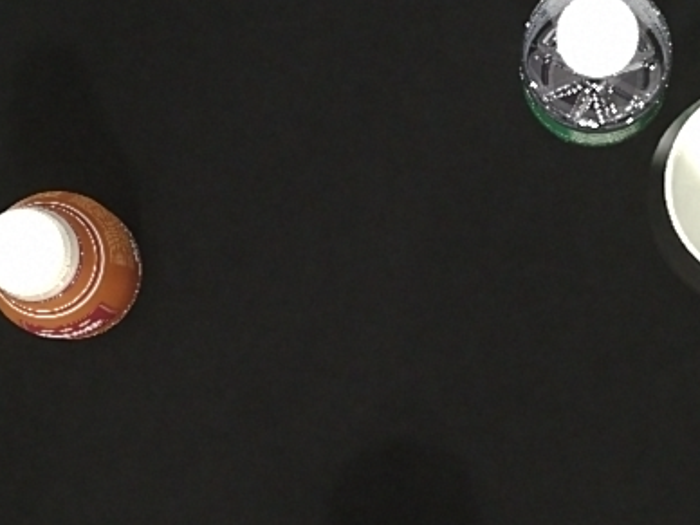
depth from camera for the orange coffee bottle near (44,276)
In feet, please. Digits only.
4.9

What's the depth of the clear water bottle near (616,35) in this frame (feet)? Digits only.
4.8

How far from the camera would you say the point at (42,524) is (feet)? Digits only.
5.4

